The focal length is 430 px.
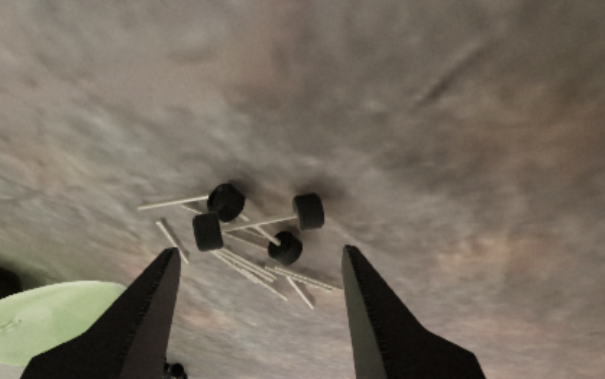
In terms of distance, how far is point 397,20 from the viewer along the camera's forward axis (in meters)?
0.067

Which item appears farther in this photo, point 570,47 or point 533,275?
point 533,275

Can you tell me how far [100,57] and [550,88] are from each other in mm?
79

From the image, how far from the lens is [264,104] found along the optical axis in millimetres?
83

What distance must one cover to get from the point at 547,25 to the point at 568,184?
0.039 m

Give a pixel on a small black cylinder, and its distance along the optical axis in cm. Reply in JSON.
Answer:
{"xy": [306, 217], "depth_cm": 9.6}

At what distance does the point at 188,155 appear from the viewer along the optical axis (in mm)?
98

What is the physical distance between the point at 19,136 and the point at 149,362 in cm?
7.0

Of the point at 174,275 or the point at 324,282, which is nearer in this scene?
the point at 174,275

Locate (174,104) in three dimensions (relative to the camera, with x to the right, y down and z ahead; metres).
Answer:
(-0.026, -0.017, 0.086)

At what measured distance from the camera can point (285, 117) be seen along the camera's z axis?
0.279 ft

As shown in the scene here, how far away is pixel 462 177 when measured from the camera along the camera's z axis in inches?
3.68

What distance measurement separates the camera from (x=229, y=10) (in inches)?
2.71

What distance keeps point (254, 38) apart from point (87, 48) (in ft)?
0.105

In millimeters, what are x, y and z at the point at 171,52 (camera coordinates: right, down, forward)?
(-24, -24, 76)

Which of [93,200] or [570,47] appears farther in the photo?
[93,200]

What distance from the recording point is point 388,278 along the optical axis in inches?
5.28

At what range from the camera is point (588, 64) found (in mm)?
70
